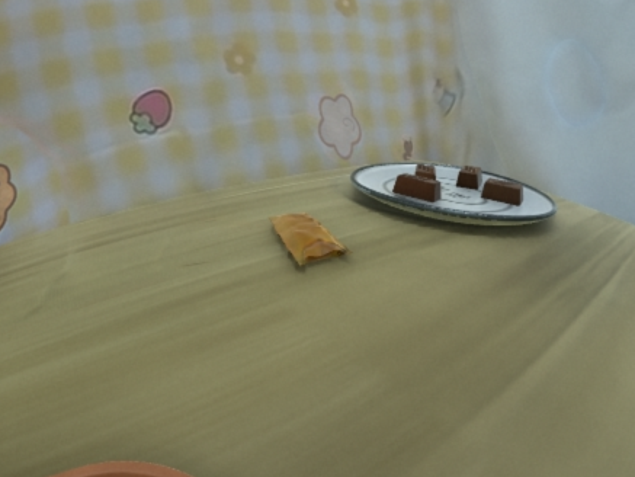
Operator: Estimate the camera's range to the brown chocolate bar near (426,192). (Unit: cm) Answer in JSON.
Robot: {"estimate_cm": 32.0}
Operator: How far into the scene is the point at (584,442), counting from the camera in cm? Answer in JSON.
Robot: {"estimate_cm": 10.1}
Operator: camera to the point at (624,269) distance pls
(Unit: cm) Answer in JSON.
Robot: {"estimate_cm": 23.3}
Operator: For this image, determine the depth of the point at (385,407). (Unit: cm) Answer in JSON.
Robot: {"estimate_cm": 12.0}
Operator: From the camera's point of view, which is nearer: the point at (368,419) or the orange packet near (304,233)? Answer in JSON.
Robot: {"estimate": "point at (368,419)"}
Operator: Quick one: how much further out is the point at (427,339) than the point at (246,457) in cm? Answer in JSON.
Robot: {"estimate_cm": 5.6}
